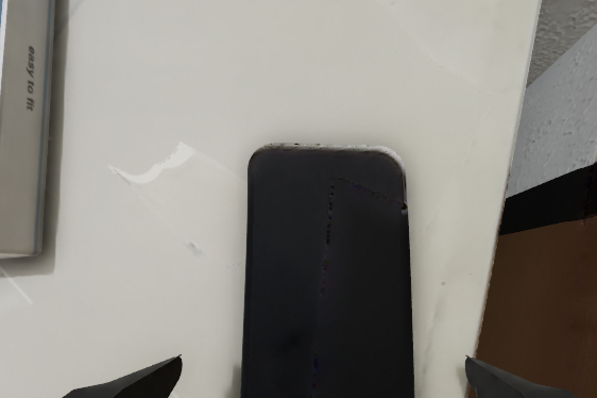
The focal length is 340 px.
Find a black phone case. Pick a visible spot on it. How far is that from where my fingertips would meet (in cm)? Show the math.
Where the fingertips would meet: pixel (322, 348), depth: about 12.7 cm
Black phone case: pixel (306, 230), depth: about 15.0 cm
Forward = object depth - fingertip depth = 15.0 - 12.7 = 2.3 cm
Right of the fingertips: about -0.7 cm
Down from the fingertips: about -4.3 cm
Total distance = sqrt(forward^2 + right^2 + down^2) = sqrt(2.3^2 + (-0.7)^2 + (-4.3)^2) = 4.9 cm
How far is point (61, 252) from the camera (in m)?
0.161
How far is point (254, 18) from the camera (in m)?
0.181
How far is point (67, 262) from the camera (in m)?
0.161
